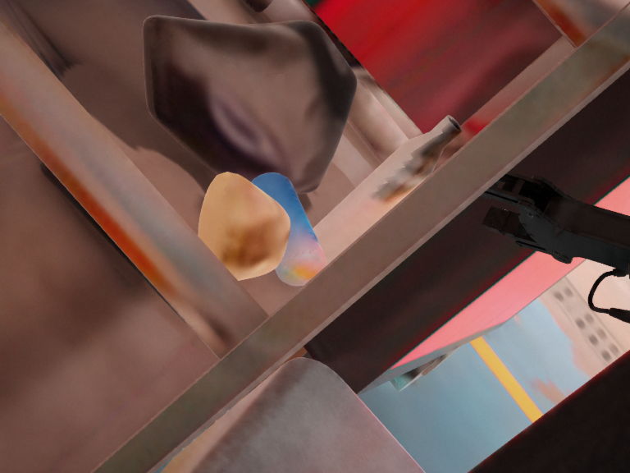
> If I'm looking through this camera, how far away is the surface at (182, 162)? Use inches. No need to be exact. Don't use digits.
forty inches
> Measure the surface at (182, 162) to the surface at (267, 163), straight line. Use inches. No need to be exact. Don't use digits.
three inches
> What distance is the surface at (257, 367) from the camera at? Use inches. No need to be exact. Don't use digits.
thirty-four inches
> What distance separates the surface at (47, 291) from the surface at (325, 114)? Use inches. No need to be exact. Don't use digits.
sixteen inches
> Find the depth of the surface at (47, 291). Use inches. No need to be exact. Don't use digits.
fifty-three inches
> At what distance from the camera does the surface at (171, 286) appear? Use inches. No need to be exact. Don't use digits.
thirty-four inches
